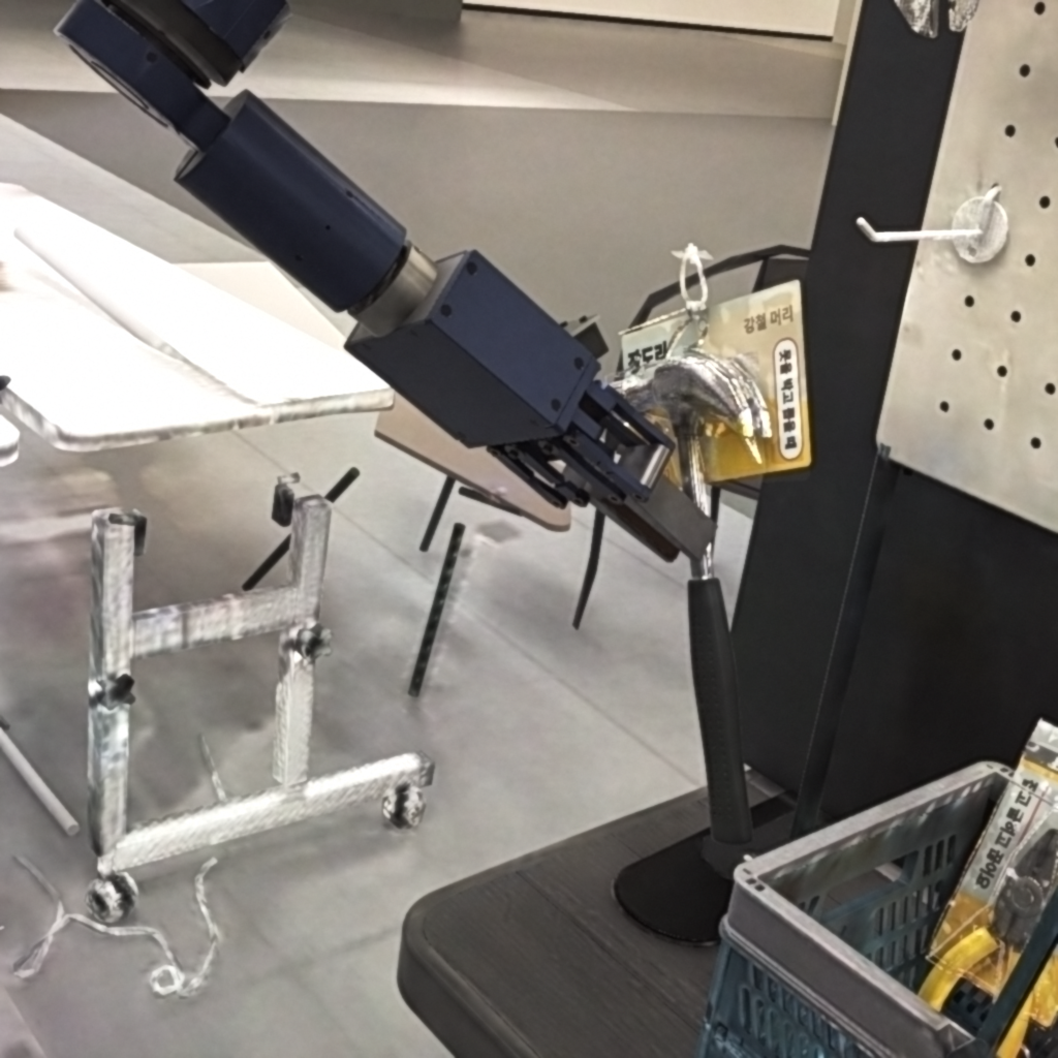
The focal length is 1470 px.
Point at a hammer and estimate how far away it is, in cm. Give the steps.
Location: (734, 401)
Edges: (698, 251), (712, 485)
Span in pixels = √((712 − 698)² + (485 − 251)²) = 234 px
Actual span ≈ 12.1 cm
Distance from the camera = focal length × actual span ÷ span in pixels = 1470 × 12.1 ÷ 234 = 76.0 cm
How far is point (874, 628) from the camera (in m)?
0.915
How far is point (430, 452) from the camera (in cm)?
264.0
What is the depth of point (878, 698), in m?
0.921
